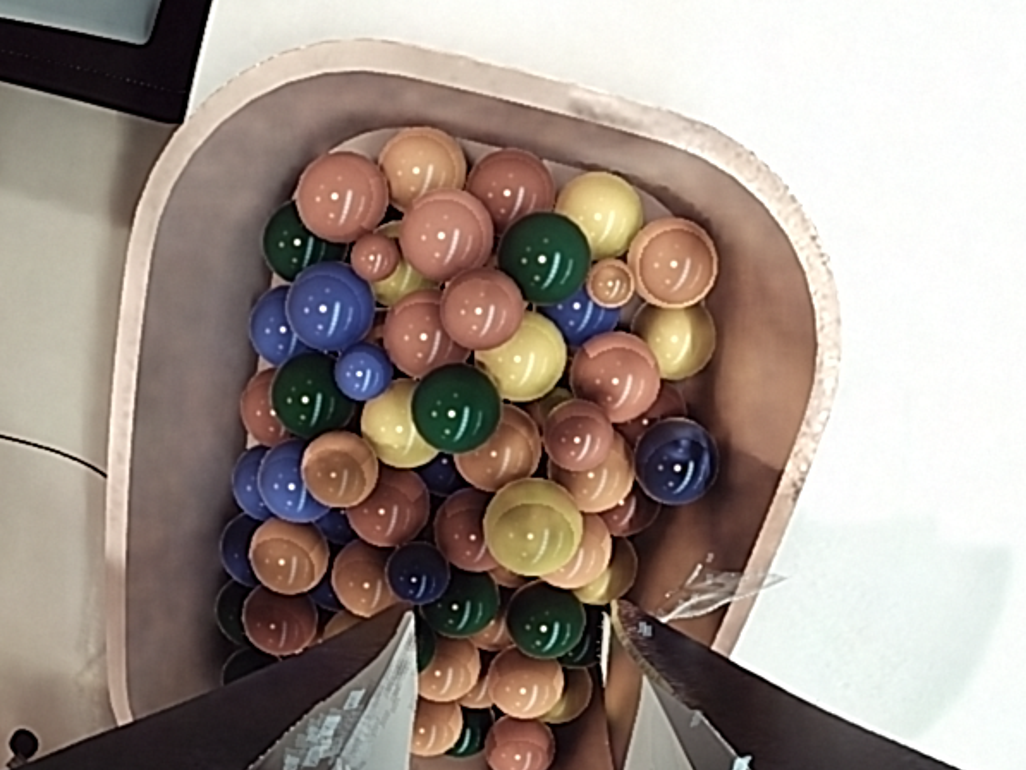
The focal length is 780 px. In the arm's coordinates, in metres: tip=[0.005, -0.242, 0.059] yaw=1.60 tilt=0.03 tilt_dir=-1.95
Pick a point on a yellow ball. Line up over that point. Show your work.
Yellow ball: at (525, 525)
Going straight down, the gripper lands at: (517, 555)
Offset right in the image ≈ 0.001 m
Offset up in the image ≈ 0.006 m
Image right, in the arm's axes = (cos(yaw), sin(yaw)) = (cos(1.60), sin(1.60)) = (-0.029, 1.000)
Image up, in the arm's axes = (-sin(yaw), cos(yaw)) = (-1.000, -0.029)
Move = offset right × image right + offset up × image up = 0.001 × (-0.029, 1.000) + 0.006 × (-1.000, -0.029) = (-0.006, 0.001) m
Target = tip + move = (0.005, -0.242) + (-0.006, 0.001) = (-0.001, -0.241) m
Distance to move = √((-0.006)² + 0.001²) = 0.006 m
Lined up to begin with (within 0.02 m)? 0.006 < 0.02, so yes
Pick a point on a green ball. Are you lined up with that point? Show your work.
Green ball: at (540, 605)
Going straight down, the gripper lands at: (517, 555)
Offset right in the image ≈ 0.004 m
Offset up in the image ≈ -0.021 m
Image right, in the arm's axes = (cos(yaw), sin(yaw)) = (cos(1.60), sin(1.60)) = (-0.029, 1.000)
Image up, in the arm's axes = (-sin(yaw), cos(yaw)) = (-1.000, -0.029)
Move = offset right × image right + offset up × image up = 0.004 × (-0.029, 1.000) + (-0.021) × (-1.000, -0.029) = (0.021, 0.005) m
Target = tip + move = (0.005, -0.242) + (0.021, 0.005) = (0.026, -0.237) m
Distance to move = √(0.021² + 0.005²) = 0.022 m
Lined up (within 0.02 m)? 0.022 ≥ 0.02, so no
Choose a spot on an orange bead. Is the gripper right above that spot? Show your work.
Orange bead: at (330, 482)
Going straight down, the gripper lands at: (517, 555)
Offset right in the image ≈ -0.034 m
Offset up in the image ≈ 0.011 m
Image right, in the arm's axes = (cos(yaw), sin(yaw)) = (cos(1.60), sin(1.60)) = (-0.029, 1.000)
Image up, in the arm's axes = (-sin(yaw), cos(yaw)) = (-1.000, -0.029)
Move = offset right × image right + offset up × image up = -0.034 × (-0.029, 1.000) + 0.011 × (-1.000, -0.029) = (-0.010, -0.034) m
Target = tip + move = (0.005, -0.242) + (-0.010, -0.034) = (-0.005, -0.276) m
Distance to move = √((-0.010)² + (-0.034)²) = 0.035 m
Lined up (within 0.02 m)? 0.035 ≥ 0.02, so no
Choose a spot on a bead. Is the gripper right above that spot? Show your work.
Bead: at (490, 318)
Going straight down, the gripper lands at: (517, 555)
Offset right in the image ≈ -0.005 m
Offset up in the image ≈ 0.041 m
Image right, in the arm's axes = (cos(yaw), sin(yaw)) = (cos(1.60), sin(1.60)) = (-0.029, 1.000)
Image up, in the arm's axes = (-sin(yaw), cos(yaw)) = (-1.000, -0.029)
Move = offset right × image right + offset up × image up = -0.005 × (-0.029, 1.000) + 0.041 × (-1.000, -0.029) = (-0.041, -0.006) m
Target = tip + move = (0.005, -0.242) + (-0.041, -0.006) = (-0.036, -0.248) m
Distance to move = √((-0.041)² + (-0.006)²) = 0.041 m
Lined up (within 0.02 m)? 0.041 ≥ 0.02, so no
